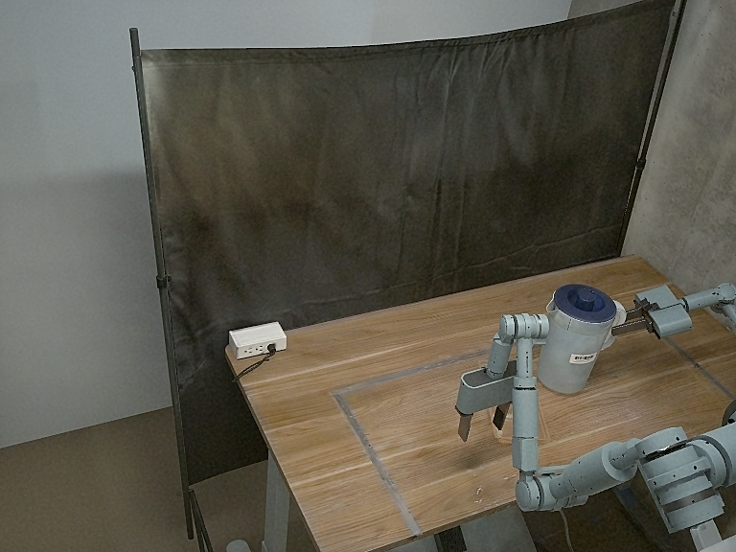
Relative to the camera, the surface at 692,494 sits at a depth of 4.3ft.
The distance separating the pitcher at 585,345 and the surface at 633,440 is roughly 2.1ft.
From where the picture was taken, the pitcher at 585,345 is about 6.8ft away.
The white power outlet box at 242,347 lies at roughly 7.1ft from the camera.
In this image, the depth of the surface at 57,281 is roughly 8.7ft.
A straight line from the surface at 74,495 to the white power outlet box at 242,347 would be 3.6ft long.
